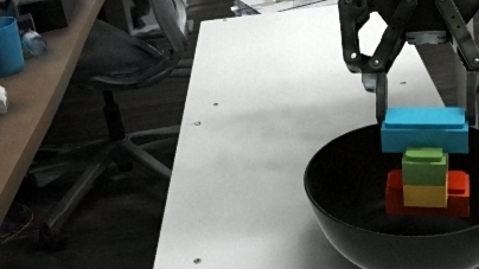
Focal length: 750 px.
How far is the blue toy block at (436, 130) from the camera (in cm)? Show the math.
True size ≈ 6.3 cm
Endpoints: (380, 130), (468, 130)
Size in pixels = 468 - 380 = 88 px
Distance from the camera = focal length × true size / size in pixels = 750 × 6.3 / 88 = 53.7 cm
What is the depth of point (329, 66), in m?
0.96
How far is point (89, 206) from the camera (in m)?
2.35
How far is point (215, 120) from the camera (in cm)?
86.8
